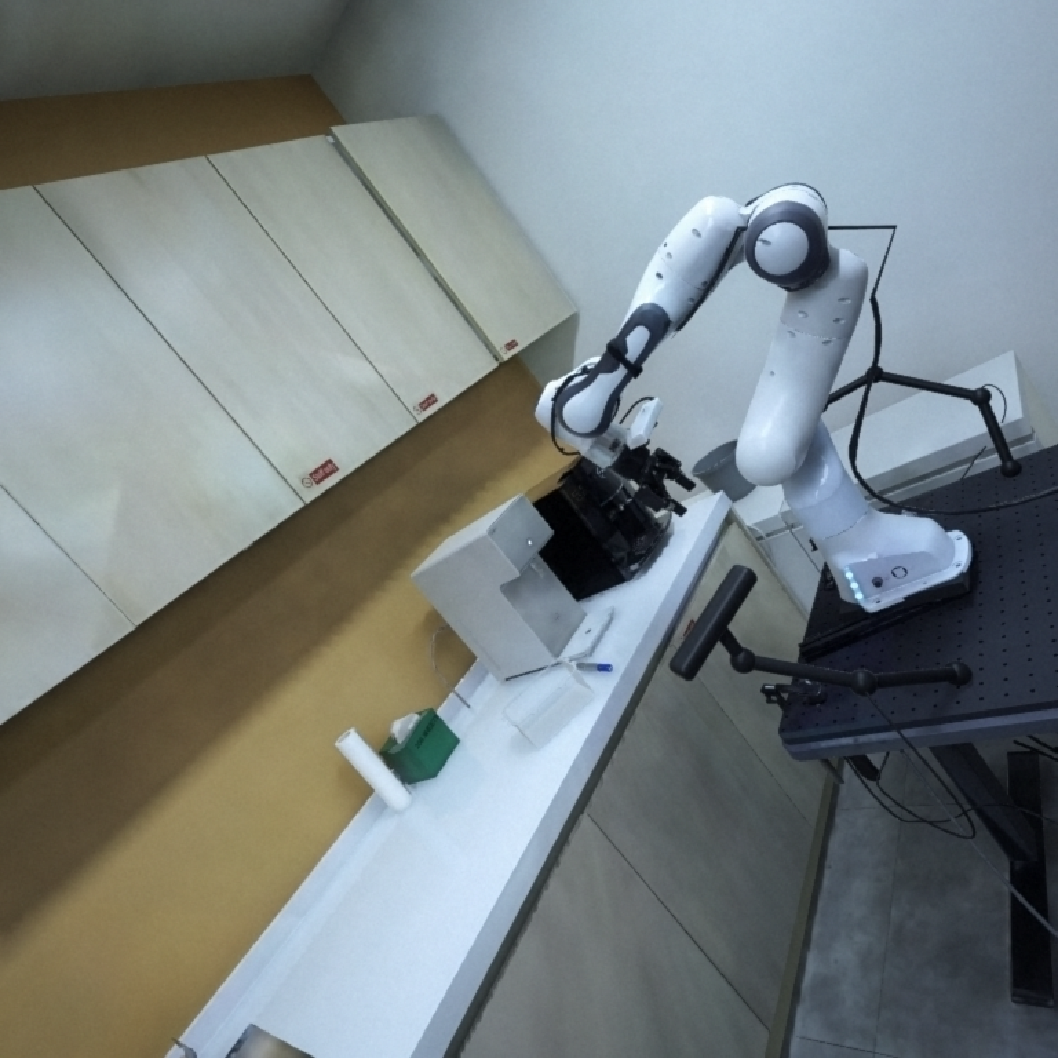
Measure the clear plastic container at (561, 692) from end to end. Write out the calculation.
Physical size ≈ 16.5 cm
Opposite edges: (519, 729), (578, 673)
Size in pixels = √((578 − 519)² + (729 − 673)²) = 81 px
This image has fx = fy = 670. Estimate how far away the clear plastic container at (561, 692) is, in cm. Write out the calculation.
Distance from the camera = focal length × physical size / size in pixels = 670 × 16.5 / 81 = 136.5 cm
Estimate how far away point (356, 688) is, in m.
1.681
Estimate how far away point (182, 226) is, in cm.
144.5
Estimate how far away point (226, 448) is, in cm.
133.6
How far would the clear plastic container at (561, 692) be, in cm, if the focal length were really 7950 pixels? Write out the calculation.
Distance from the camera = focal length × physical size / size in pixels = 7950 × 16.5 / 81 = 1619.4 cm
